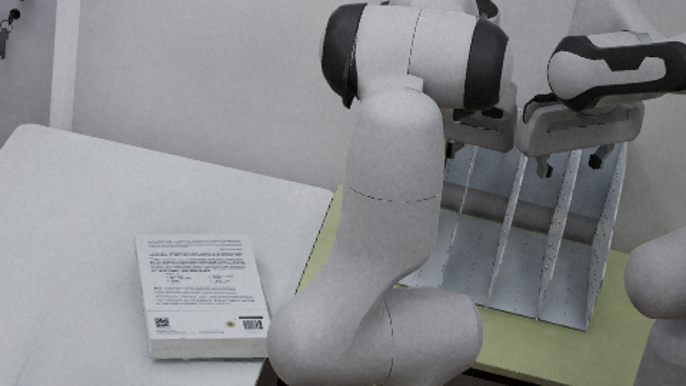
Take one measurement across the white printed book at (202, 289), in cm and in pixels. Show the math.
Physical span ≈ 18.7 cm
Edge pixels: (140, 291), (261, 289)
Span in pixels = √((261 - 140)² + (291 - 289)²) = 121 px
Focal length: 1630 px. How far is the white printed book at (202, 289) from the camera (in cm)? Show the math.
Depth = focal length · physical span / span in pixels = 1630 · 18.7 / 121 = 251.9 cm
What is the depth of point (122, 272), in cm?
259.2
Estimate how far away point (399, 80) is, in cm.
178.7
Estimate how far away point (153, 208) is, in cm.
275.7
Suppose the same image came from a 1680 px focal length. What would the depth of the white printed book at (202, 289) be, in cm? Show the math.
Depth = focal length · physical span / span in pixels = 1680 · 18.7 / 121 = 259.6 cm
